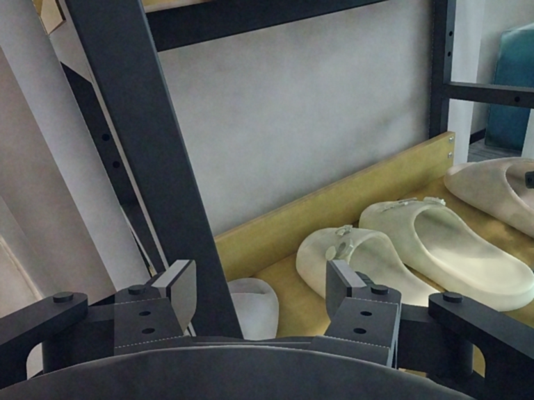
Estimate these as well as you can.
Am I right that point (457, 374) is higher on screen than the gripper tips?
no

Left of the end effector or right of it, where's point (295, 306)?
right

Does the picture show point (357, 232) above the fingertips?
yes

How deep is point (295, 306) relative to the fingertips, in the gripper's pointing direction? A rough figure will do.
12 inches

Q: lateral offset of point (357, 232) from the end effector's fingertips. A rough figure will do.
5 inches to the right

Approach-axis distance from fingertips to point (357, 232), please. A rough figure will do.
12 inches

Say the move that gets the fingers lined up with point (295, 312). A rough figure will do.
2 inches to the right, 5 inches down

